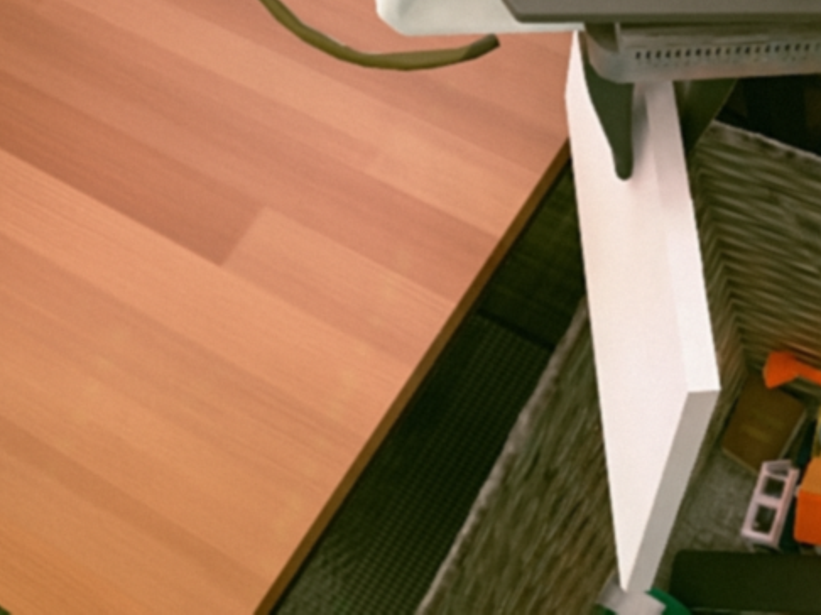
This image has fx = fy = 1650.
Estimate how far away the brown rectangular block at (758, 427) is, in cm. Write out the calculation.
True span ≈ 6.9 cm
Endpoints: (738, 464), (780, 389)
Span in the image = √((780 - 738)² + (464 - 389)²) = 86 px
Distance = focal length × true span / span in the image = 1650 × 6.9 / 86 = 132.4 cm
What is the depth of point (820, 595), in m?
1.194
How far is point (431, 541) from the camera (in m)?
1.182
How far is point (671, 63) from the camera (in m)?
0.492
